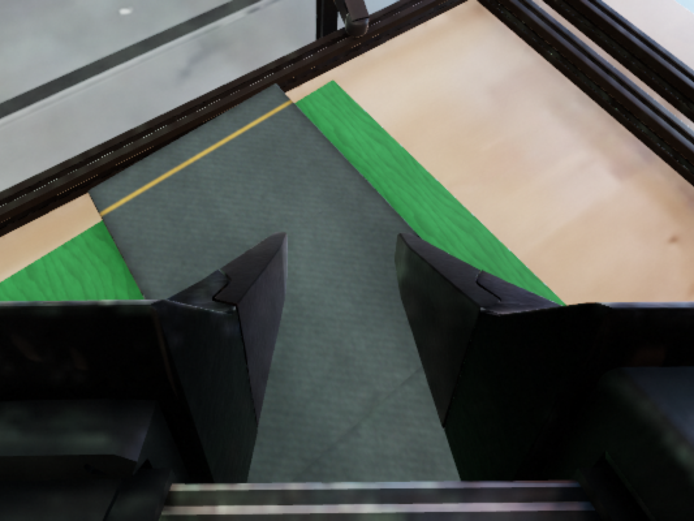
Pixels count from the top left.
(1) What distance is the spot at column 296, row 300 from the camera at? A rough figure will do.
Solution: 14 cm
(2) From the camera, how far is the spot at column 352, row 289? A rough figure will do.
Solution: 15 cm
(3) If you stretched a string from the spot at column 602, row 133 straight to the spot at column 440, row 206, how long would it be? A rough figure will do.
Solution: 25 cm
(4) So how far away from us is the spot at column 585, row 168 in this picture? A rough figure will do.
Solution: 30 cm
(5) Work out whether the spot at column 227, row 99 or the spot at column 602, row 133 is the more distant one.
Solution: The spot at column 602, row 133
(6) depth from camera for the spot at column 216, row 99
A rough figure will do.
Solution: 28 cm
